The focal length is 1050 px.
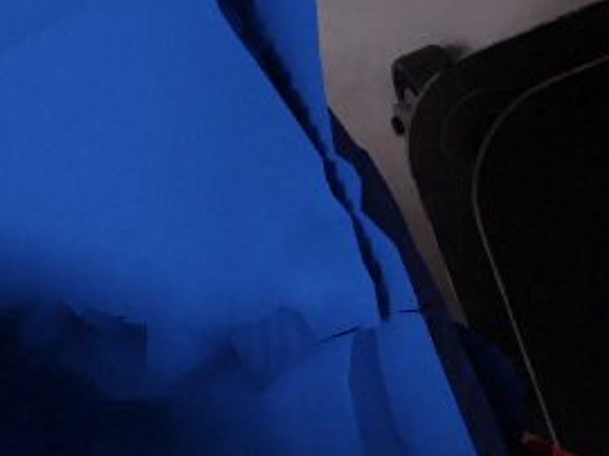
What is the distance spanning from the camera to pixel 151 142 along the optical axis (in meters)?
0.115

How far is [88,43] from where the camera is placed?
0.371 feet

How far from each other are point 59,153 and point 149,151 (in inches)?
0.42

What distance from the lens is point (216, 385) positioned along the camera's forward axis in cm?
12.7

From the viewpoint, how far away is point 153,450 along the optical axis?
0.455 feet

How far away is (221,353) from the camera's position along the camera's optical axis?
12.8 cm

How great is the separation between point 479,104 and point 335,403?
2.663ft

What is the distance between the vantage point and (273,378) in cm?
12.2

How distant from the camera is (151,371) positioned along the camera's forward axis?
12.7 centimetres

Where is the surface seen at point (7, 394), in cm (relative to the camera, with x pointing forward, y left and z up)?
(13.6, 3.9, -2.2)

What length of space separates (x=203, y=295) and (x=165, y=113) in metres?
0.022

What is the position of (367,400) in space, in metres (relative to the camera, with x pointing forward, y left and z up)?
(0.120, -0.007, -0.019)

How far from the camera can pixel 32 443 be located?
14.6cm

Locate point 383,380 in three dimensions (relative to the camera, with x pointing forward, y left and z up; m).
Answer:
(0.123, -0.009, -0.017)

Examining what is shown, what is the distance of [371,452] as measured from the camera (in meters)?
0.118

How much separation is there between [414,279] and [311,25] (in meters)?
0.032
